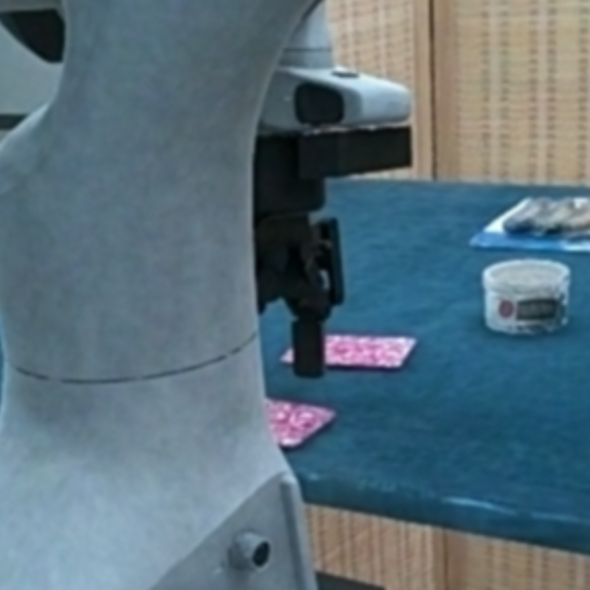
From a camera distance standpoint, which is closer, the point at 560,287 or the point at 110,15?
the point at 110,15

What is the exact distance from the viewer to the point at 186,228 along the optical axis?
19.33 inches

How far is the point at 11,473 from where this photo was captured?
20.16 inches

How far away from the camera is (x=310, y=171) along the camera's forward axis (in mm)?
737

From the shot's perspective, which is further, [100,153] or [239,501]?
[239,501]

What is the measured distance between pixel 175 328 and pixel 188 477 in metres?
0.060

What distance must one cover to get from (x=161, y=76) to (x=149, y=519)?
16.8cm

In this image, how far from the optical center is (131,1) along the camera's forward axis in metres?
0.443

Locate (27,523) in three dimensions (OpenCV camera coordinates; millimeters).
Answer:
(-104, 89, 493)

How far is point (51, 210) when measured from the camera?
48.2 cm

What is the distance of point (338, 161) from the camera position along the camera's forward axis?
727 millimetres

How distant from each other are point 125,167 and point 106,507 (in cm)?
13.1

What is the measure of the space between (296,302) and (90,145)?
40.2 centimetres

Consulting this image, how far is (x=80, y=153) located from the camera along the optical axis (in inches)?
18.53

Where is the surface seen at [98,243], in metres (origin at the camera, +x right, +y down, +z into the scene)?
(-0.074, -0.020, 0.483)

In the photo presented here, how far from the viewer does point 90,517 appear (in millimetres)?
490

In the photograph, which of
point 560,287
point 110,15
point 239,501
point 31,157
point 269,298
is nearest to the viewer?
point 110,15
